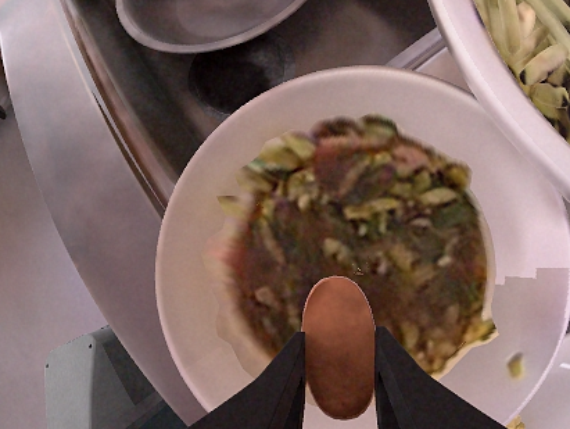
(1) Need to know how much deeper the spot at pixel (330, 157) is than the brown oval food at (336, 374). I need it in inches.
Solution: Approximately 3.2 in
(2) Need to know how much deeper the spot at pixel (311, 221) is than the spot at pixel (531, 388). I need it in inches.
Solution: Approximately 2.9 in
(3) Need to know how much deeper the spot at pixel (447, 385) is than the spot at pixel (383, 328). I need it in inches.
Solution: Approximately 2.1 in
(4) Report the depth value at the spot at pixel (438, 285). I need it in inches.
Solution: Approximately 6.8 in
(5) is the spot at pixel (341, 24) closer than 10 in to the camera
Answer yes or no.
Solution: No
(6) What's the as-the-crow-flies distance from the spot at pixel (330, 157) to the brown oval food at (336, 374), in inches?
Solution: Approximately 4.6 in
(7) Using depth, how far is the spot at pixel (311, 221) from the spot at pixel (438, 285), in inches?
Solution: Approximately 3.0 in
